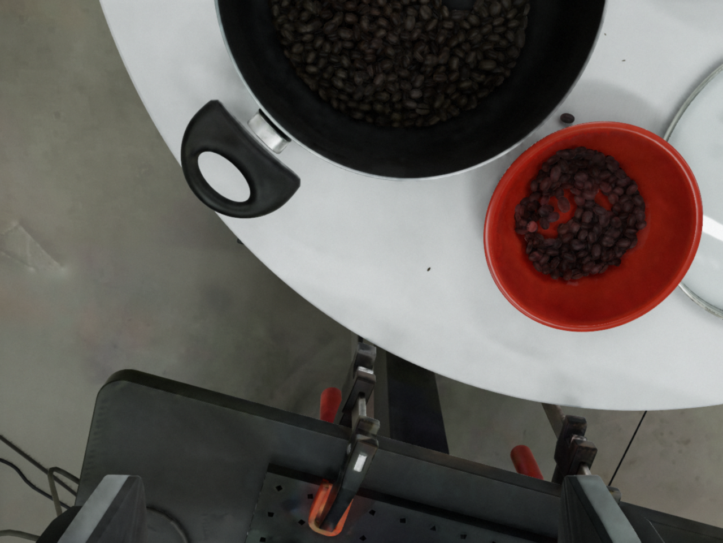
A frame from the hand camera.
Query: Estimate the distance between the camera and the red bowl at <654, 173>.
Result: 56.6 cm
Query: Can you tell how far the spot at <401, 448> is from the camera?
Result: 58.5 cm
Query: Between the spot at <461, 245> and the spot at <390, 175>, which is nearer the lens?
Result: the spot at <390, 175>
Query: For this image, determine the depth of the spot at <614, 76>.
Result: 57.0 cm
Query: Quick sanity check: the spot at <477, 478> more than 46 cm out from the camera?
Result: yep
